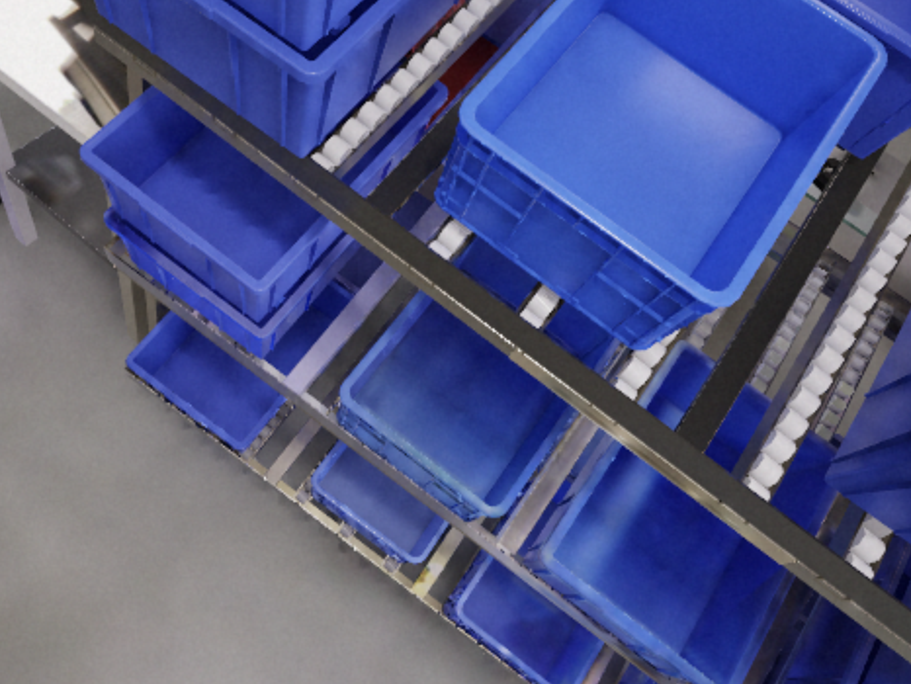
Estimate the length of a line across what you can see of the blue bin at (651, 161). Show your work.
Actual span ≈ 33.3 cm
Opposite edges: (522, 39), (789, 217)
Span in pixels = √((789 − 522)² + (217 − 39)²) = 321 px
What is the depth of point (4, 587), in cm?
177.8
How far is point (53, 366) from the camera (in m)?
2.04
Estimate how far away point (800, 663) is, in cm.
127.8
